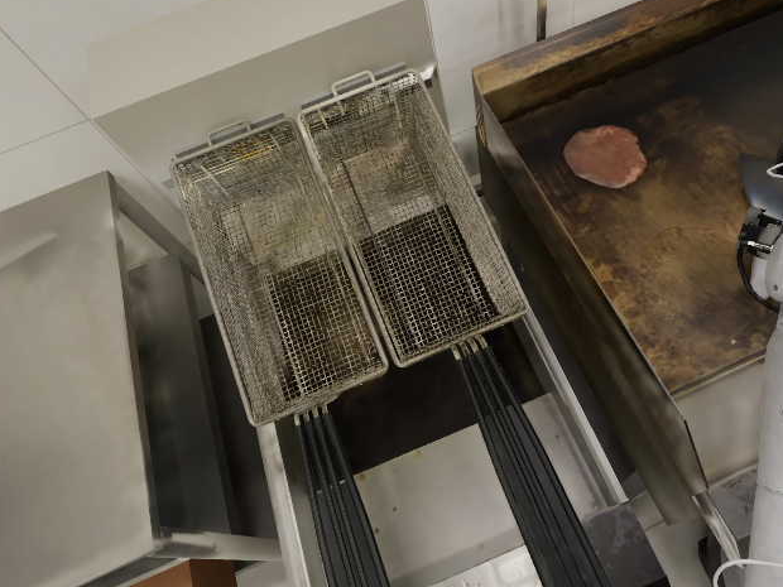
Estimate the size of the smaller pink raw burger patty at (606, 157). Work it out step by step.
Actual span ≈ 11.7 cm
Opposite edges: (572, 171), (638, 144)
Span in the image = sqrt((638 - 572)^2 + (171 - 144)^2) = 71 px
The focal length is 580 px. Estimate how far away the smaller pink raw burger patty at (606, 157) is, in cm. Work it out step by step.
Depth = focal length * actual span / span in the image = 580 * 11.7 / 71 = 95.6 cm
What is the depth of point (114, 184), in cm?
109.8
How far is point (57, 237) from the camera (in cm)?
102.9
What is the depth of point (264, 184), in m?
0.845
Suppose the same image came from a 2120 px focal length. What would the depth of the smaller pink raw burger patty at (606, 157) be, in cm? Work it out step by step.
Depth = focal length * actual span / span in the image = 2120 * 11.7 / 71 = 349.4 cm
